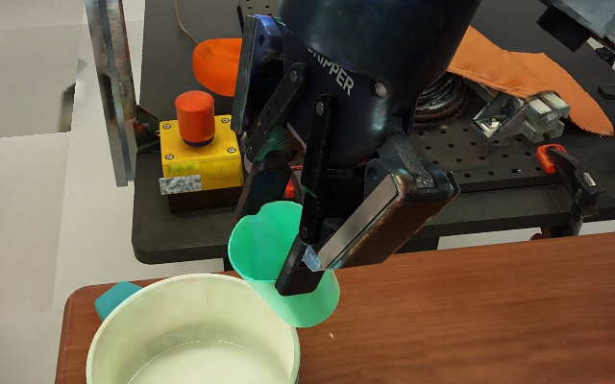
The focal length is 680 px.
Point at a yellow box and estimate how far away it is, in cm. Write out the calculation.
Position in the image: (201, 146)
Edge pixels: (191, 91), (204, 209)
Size in pixels = √((204 − 191)² + (209 − 91)²) = 119 px
Real size ≈ 11.3 cm
Distance = focal length × real size ÷ size in pixels = 680 × 11.3 ÷ 119 = 64.6 cm
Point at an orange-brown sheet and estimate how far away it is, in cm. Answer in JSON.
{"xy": [490, 63], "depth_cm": 76.6}
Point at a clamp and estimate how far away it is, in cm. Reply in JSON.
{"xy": [570, 172], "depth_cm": 66.1}
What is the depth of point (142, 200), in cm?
66.8
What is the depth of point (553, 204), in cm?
67.6
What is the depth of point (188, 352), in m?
0.47
